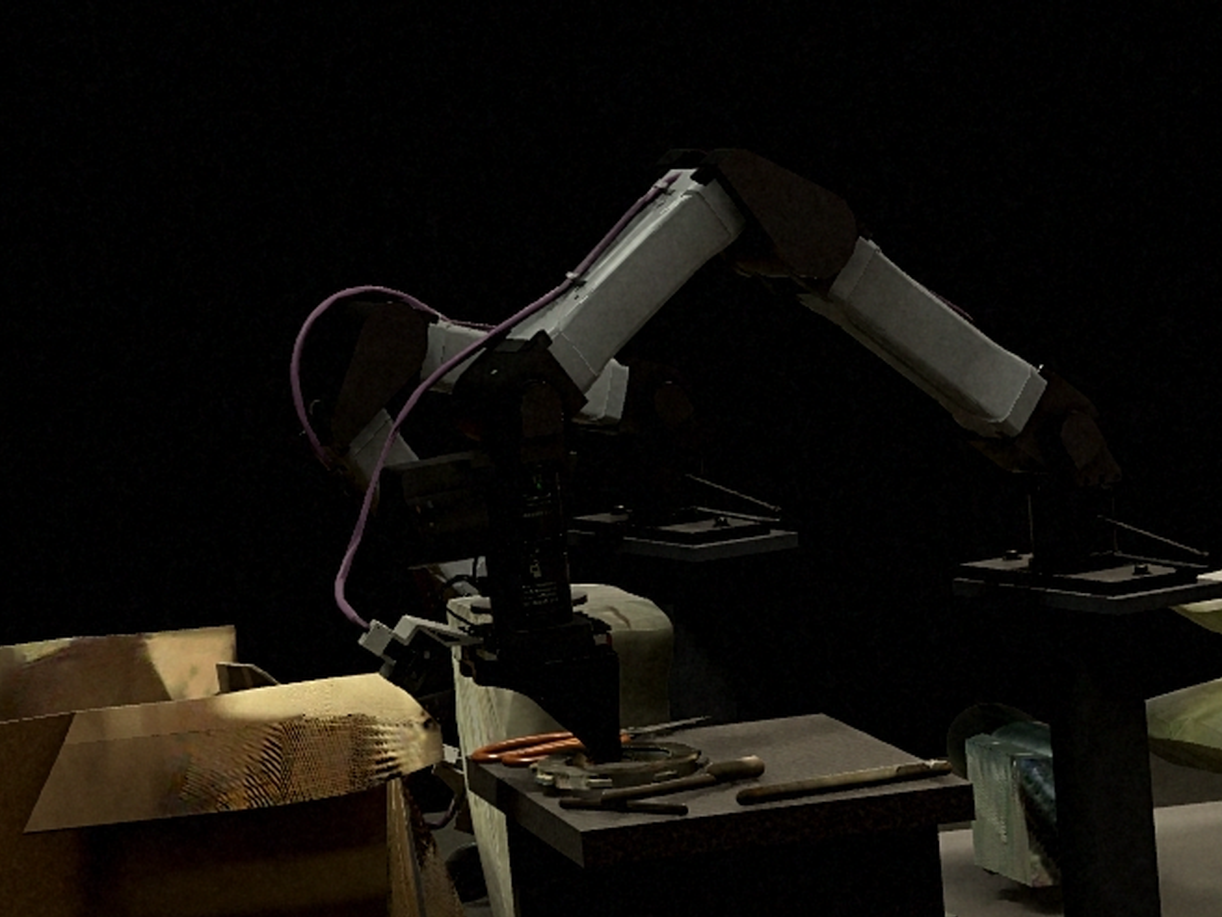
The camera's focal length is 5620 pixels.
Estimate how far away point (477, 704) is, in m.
4.269
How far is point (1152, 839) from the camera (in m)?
4.163
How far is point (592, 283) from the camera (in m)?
3.901
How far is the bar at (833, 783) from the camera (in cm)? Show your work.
True size ≈ 15.1 cm
Opposite edges: (735, 798), (952, 766)
Apparent size = √((952 - 735)² + (798 - 766)²) = 219 px
Distance from the camera = focal length · true size / apparent size = 5620 · 15.1 / 219 = 387.5 cm
